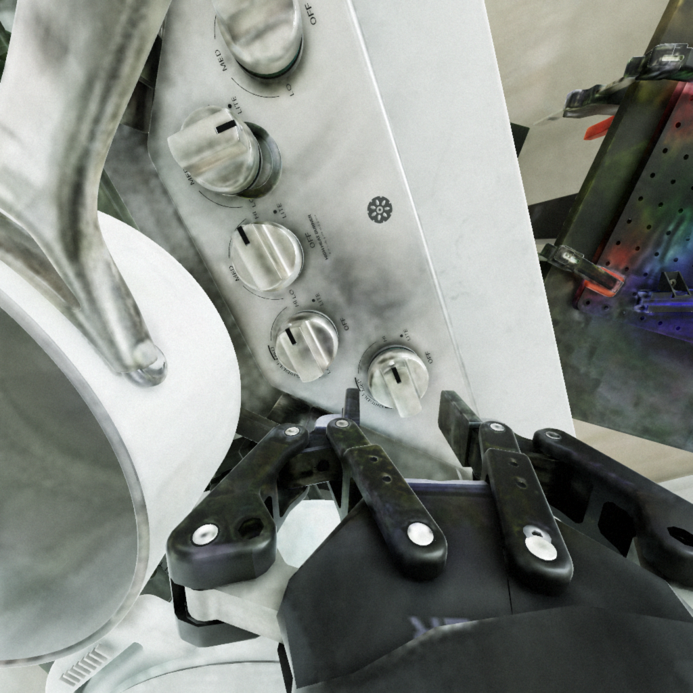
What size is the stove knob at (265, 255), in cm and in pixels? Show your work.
True span ≈ 4.2 cm
Edge pixels: (257, 221), (275, 291)
Apparent span = √((275 - 257)² + (291 - 221)²) = 72 px
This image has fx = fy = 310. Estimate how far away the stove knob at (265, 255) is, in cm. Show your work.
Depth = focal length · true span / apparent span = 310 · 4.2 / 72 = 18.1 cm
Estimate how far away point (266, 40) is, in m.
0.159
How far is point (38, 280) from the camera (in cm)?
8.7
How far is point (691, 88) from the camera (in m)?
0.331
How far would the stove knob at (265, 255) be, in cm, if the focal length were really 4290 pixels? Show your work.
Depth = focal length · true span / apparent span = 4290 · 4.2 / 72 = 250.2 cm
